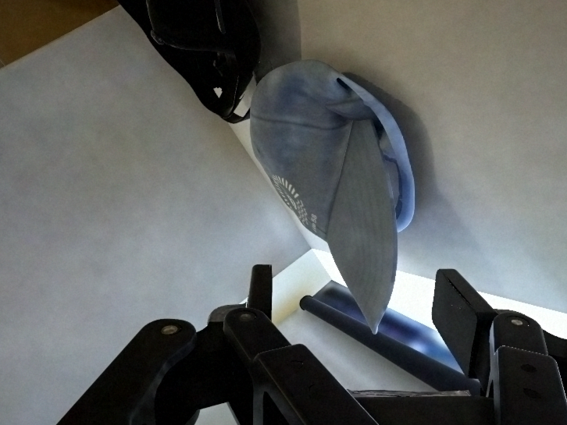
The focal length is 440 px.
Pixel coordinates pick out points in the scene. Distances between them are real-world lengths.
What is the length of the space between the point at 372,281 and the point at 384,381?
158 millimetres

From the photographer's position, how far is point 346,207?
301mm

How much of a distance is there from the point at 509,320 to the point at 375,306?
6.85 inches

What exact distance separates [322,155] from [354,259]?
7.8cm

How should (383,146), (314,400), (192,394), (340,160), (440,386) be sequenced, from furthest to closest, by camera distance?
(440,386)
(340,160)
(383,146)
(192,394)
(314,400)

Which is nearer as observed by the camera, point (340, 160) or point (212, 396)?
point (212, 396)

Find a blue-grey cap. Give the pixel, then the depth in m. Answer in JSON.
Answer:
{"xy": [325, 178], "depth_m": 0.316}

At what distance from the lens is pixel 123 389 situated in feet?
0.28

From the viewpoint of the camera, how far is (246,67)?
1.084 ft

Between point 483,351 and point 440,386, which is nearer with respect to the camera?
point 483,351

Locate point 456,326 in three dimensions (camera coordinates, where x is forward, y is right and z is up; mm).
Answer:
(138, 55, -36)

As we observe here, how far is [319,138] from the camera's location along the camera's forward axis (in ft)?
1.04

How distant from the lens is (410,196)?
0.990ft

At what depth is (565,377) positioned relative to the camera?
11.1 cm

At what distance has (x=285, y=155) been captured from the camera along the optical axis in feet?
1.08

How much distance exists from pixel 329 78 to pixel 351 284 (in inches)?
5.66

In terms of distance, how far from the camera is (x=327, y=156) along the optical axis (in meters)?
0.32

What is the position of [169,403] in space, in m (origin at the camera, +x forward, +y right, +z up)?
(0.110, -0.029, -0.048)
